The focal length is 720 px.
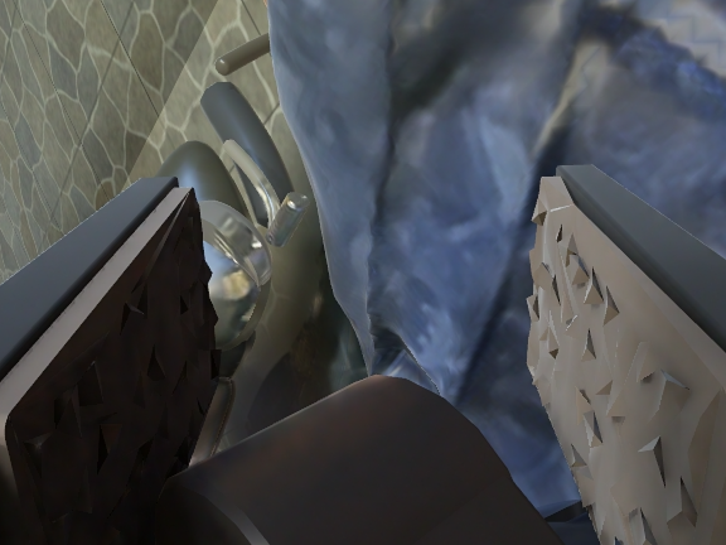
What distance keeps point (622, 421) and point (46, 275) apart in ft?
0.15

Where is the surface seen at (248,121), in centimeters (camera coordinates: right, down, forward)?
(-11.9, -15.8, 75.4)

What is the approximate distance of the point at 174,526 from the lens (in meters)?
0.05

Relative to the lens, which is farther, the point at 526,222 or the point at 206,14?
the point at 206,14

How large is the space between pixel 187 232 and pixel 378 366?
0.13 m

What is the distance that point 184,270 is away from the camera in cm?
7.3

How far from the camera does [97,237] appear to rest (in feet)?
0.20

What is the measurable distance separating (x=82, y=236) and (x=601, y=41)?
0.10 metres

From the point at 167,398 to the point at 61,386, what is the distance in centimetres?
2.2

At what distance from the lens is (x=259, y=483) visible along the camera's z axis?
0.153ft

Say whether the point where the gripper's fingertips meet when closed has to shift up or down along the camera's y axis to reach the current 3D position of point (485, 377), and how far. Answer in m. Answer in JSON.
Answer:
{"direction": "down", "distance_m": 0.023}

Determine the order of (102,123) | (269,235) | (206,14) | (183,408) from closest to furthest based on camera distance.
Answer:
1. (183,408)
2. (269,235)
3. (206,14)
4. (102,123)

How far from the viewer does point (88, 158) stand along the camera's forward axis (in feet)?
5.84

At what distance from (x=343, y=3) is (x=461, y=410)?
0.320 ft

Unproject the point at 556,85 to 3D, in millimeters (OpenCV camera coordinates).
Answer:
(36, -35, 132)

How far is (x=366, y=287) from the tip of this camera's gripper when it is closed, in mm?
95

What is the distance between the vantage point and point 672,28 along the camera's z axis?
118mm

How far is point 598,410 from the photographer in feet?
0.20

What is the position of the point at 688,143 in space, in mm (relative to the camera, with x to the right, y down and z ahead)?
(57, -23, 123)

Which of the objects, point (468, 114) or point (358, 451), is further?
point (468, 114)

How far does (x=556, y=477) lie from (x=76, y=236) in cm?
13.0

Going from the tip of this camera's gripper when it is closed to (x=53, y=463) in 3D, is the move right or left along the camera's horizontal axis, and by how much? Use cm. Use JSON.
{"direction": "left", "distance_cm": 1.9}

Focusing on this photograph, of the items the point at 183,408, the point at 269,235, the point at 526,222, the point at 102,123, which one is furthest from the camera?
the point at 102,123

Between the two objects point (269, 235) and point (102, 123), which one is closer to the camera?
point (269, 235)

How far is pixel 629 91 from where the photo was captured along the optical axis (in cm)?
12.6

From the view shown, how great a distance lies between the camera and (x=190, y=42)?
1.28 m

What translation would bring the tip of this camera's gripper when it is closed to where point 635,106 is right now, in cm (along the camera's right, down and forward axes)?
(4.8, -3.1, 4.3)
